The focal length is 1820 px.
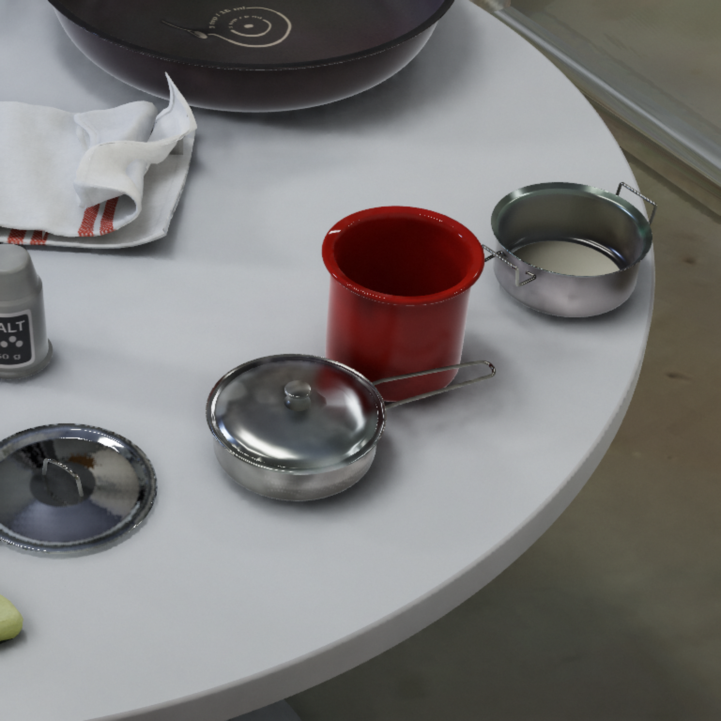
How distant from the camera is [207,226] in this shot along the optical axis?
1163 millimetres

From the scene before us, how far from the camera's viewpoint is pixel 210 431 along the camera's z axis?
101.3cm

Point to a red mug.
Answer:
(380, 304)

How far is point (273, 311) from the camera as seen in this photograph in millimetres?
1100

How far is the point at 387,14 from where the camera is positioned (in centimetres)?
138.3

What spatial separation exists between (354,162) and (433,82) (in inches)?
4.94

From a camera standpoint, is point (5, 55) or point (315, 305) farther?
point (5, 55)

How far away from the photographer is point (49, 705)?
2.812 ft

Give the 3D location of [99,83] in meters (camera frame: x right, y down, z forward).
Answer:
(-0.185, -0.197, 1.290)

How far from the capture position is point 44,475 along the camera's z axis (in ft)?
3.186

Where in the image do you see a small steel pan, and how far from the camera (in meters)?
(305, 484), 0.962 meters

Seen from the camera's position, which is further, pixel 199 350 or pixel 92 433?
pixel 199 350

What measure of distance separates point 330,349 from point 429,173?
22.9 cm

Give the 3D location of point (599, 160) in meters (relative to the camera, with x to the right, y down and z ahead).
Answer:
(0.165, -0.138, 1.253)

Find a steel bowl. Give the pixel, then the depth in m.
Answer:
(578, 266), 1.154 m

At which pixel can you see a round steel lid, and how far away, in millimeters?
[288,395], 972 millimeters

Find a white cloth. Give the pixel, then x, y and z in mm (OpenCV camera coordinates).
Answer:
[123,197], at (-150, -103, 1145)

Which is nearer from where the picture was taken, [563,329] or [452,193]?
[563,329]

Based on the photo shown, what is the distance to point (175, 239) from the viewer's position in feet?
3.774

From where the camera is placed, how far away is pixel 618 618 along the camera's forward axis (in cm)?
192.4

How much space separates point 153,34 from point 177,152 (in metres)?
0.167

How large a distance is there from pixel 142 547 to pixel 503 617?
3.361ft
